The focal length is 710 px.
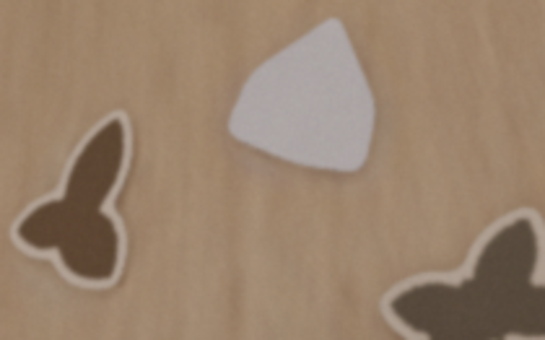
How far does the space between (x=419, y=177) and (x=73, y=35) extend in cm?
18.1

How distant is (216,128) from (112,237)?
59 mm

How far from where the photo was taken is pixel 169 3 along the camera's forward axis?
0.33 m

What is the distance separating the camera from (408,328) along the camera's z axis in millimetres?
228

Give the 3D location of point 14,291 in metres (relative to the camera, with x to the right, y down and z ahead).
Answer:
(-0.102, 0.051, 0.305)

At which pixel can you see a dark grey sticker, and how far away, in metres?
[502, 312], 0.216 metres

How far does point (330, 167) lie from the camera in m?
0.27

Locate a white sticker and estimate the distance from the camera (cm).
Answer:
(320, 110), 27.7 cm

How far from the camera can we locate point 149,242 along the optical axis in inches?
11.34

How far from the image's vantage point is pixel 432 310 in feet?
0.74

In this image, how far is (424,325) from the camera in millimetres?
226

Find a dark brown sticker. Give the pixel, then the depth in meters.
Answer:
[53, 224], 0.308 meters

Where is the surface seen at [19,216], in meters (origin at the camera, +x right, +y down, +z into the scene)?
(-0.102, 0.021, 0.317)

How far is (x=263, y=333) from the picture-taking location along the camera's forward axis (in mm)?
252

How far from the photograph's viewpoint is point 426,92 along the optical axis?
0.26 meters
